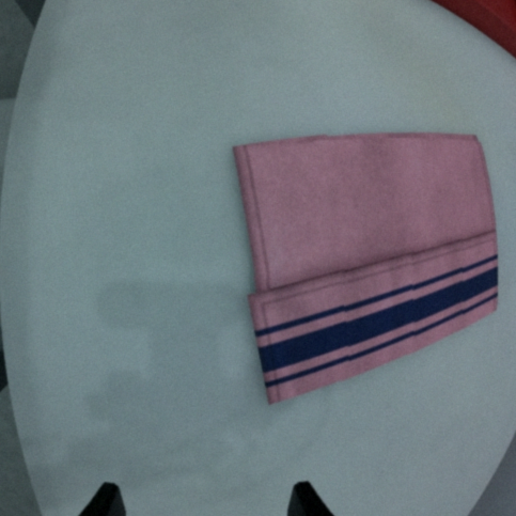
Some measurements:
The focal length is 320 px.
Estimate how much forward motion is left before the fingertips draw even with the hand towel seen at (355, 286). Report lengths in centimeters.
11.5 centimeters.
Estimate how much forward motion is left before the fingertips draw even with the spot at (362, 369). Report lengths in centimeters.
11.3 centimeters.
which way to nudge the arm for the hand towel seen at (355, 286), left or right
Right.
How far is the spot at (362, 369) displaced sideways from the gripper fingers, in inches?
4.6 inches right.
